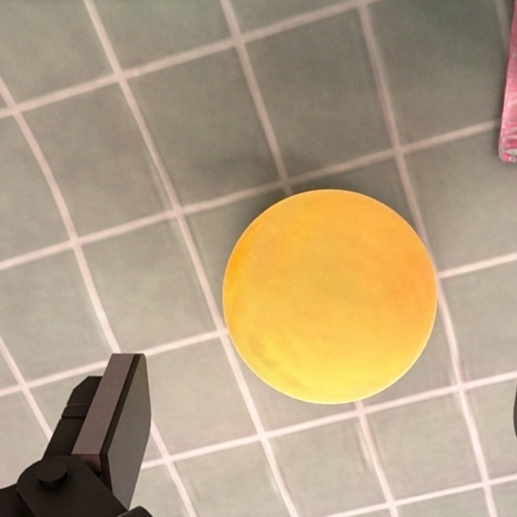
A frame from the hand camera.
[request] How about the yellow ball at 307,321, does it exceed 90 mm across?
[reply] No
